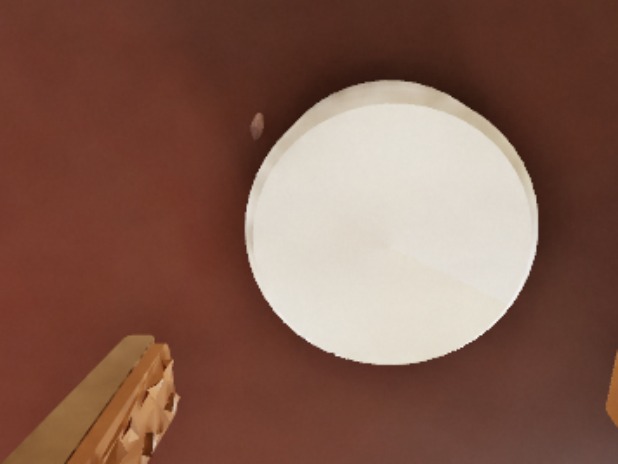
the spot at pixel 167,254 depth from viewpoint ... 120 millimetres
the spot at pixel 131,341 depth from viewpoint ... 77 millimetres
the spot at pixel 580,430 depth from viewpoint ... 124 millimetres
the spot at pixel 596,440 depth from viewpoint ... 124 millimetres
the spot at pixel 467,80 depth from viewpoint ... 100 millimetres
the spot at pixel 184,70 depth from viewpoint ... 105 millimetres
